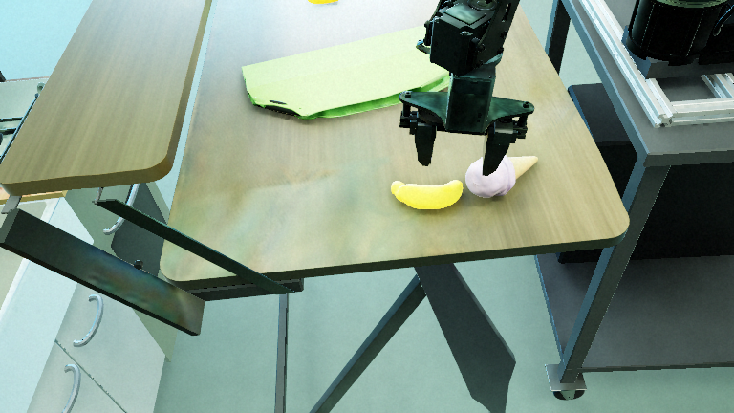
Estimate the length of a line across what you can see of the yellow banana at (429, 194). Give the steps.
Real size ~ 6.3 cm
Opposite edges: (394, 195), (461, 194)
Apparent size = sqrt((461 - 394)**2 + (195 - 194)**2) = 67 px
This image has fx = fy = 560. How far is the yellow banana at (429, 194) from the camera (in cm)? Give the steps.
Depth = focal length * real size / apparent size = 560 * 6.3 / 67 = 52.7 cm
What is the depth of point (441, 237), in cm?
50.3
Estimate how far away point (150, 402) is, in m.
1.107
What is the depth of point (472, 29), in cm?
34.4
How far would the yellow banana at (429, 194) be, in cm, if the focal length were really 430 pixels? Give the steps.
Depth = focal length * real size / apparent size = 430 * 6.3 / 67 = 40.4 cm
